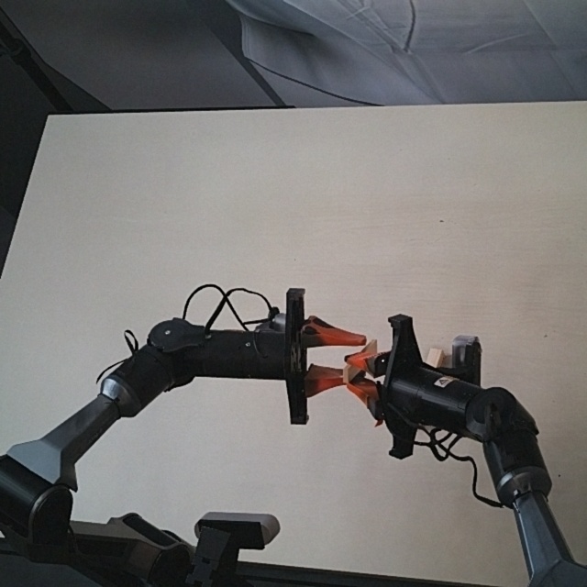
Prompt: What distance is pixel [15, 40] from the camera at (metres)? Round it.
Response: 2.8 meters

Prompt: I need to know: is pixel [252, 195] nearer the camera than pixel [583, 483] is? Return a boolean.
Response: false

Prompt: Pixel [368, 147] is how far from the camera (metres)? Round it.
Response: 2.6 meters

